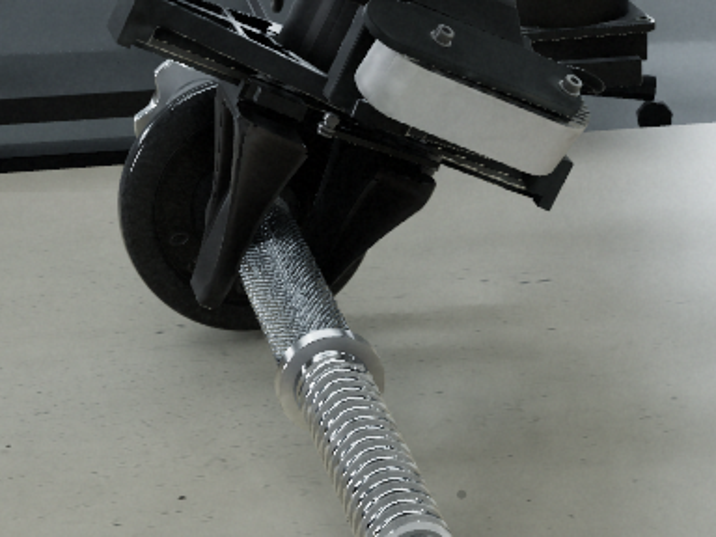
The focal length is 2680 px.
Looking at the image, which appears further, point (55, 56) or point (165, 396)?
point (55, 56)

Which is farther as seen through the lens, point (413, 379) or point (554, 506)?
point (413, 379)

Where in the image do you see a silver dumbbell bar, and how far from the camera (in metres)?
(381,500), 0.739 metres

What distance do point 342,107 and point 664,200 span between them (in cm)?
28.8

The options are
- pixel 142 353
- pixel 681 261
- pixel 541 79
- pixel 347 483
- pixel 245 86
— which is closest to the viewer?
pixel 347 483

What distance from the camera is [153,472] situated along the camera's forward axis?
2.740ft

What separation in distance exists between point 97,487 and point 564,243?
0.298 m

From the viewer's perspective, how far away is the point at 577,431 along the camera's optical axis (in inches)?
33.75

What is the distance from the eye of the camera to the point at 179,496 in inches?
32.04

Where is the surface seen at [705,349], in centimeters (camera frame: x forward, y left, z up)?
(93.1, -12.1, -2.8)

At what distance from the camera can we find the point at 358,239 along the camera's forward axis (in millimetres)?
904

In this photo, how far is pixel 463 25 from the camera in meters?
0.830

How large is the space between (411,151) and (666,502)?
0.165m

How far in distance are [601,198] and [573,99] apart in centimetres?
29.8

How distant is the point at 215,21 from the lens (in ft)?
2.887

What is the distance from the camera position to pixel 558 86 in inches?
32.71

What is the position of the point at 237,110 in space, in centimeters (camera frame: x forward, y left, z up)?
(87.9, 3.9, 5.2)

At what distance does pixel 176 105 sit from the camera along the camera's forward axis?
93.5cm
